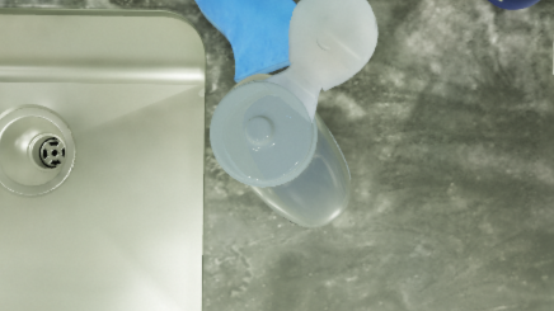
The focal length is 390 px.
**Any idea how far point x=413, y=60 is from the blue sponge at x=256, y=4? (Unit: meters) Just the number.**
0.145

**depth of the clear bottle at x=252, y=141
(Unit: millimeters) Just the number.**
109

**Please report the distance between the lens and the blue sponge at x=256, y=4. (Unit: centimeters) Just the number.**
33.8

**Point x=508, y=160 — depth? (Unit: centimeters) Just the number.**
33.0

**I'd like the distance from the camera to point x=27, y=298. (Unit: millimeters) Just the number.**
519

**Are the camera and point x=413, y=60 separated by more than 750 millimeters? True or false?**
false

